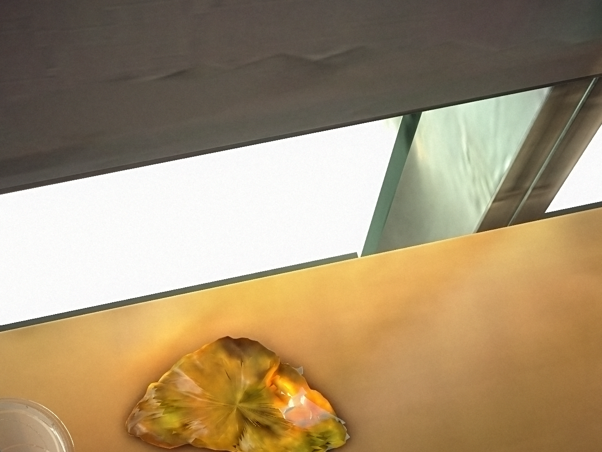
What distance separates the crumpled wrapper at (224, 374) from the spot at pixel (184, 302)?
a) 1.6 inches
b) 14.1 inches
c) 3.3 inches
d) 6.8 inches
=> c) 3.3 inches
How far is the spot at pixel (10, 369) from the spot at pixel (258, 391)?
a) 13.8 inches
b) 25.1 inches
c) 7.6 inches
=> c) 7.6 inches
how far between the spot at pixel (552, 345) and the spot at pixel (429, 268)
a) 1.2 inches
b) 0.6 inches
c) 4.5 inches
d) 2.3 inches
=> c) 4.5 inches
